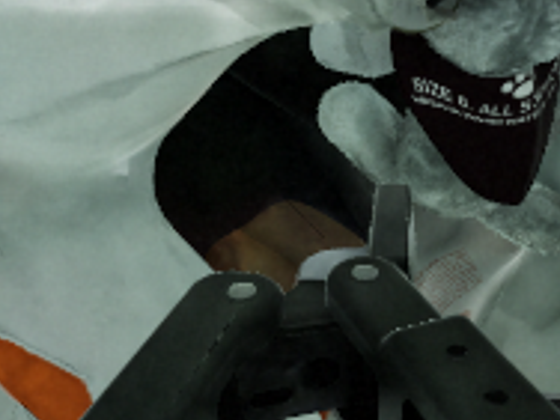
the surface at (490, 210) minus the surface at (350, 278) depth: 16.3 cm
the surface at (105, 150) minus the surface at (367, 409) depth: 12.6 cm
the surface at (358, 210) minus the surface at (436, 90) depth: 14.6 cm
the surface at (308, 180) camera depth: 36.0 cm
the surface at (367, 409) distance from the surface at (350, 278): 2.3 cm
